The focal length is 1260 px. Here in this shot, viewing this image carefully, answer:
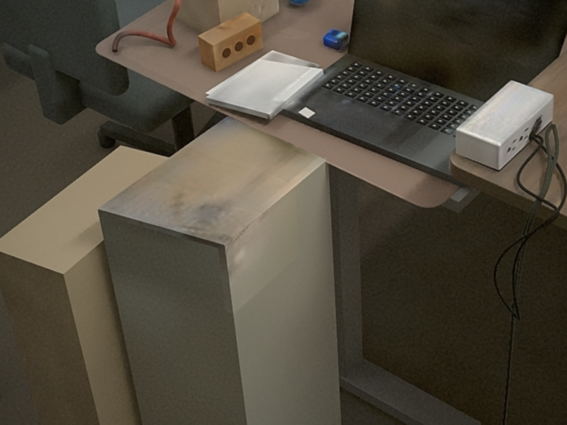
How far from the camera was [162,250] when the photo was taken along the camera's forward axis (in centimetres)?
186.7

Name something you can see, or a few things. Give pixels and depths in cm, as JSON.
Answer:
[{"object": "white power outlet box", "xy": [515, 120], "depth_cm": 170.2}, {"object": "brick", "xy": [232, 40], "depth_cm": 210.9}]

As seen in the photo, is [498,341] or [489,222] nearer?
[498,341]

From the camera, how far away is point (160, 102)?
251.5cm

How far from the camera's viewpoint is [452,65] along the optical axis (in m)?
2.009

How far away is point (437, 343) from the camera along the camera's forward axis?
267.6 cm

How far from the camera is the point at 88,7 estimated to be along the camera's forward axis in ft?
7.542

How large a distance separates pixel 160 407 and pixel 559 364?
2.990 ft

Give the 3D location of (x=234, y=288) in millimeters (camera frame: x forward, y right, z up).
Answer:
(1862, -72, -112)

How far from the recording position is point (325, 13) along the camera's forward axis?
224.0 cm

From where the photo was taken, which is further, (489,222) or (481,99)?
(489,222)

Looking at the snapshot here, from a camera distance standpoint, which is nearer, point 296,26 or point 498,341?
point 296,26

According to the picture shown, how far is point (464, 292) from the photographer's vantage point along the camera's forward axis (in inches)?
109.68

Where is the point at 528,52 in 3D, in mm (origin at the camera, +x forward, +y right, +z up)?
(1931, 374, 244)

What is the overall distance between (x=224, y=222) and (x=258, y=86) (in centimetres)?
31.2

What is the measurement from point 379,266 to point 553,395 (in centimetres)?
51.6

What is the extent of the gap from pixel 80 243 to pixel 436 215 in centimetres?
124.3

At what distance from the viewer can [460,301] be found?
2.766 metres
